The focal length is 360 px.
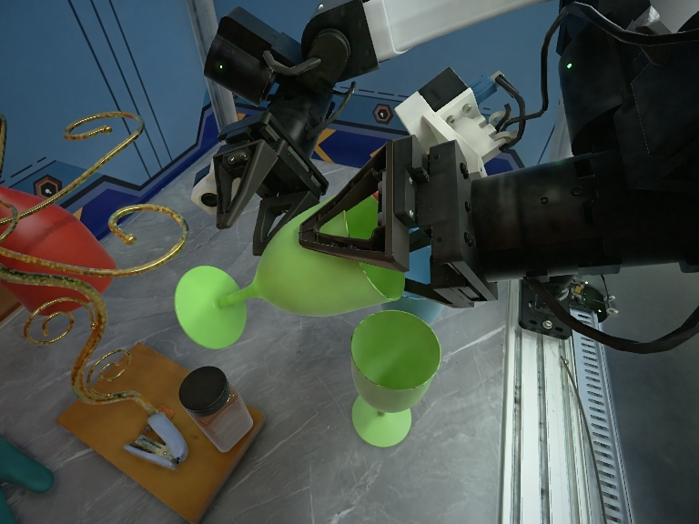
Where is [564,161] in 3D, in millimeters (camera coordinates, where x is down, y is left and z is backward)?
(-50, -106, -177)

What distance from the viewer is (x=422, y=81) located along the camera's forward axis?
726 millimetres

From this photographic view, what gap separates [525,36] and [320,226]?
63.5 centimetres

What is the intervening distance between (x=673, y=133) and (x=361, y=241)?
121mm

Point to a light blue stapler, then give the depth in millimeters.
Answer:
[174,448], 378 millimeters

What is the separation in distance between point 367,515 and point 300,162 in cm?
36.9

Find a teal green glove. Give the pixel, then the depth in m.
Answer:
[15,472], 0.379 m

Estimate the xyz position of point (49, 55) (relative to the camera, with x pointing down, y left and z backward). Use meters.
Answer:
(-0.308, 0.449, -0.536)

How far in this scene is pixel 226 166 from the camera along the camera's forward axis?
32.7 cm

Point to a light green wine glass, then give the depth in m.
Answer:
(384, 348), 0.396 m

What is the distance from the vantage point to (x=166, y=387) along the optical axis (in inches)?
17.57

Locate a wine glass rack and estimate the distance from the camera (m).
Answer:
[96, 419], 0.419 m

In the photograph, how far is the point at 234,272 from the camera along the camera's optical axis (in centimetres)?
60.7

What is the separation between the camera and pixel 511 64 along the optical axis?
2.151ft

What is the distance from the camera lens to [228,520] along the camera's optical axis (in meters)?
0.372

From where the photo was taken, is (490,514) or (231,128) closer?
(231,128)

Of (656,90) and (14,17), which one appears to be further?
(14,17)

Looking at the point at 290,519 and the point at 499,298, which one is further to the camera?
the point at 499,298

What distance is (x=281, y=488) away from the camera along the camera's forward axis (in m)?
0.392

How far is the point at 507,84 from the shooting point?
221 millimetres

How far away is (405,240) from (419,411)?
344 millimetres
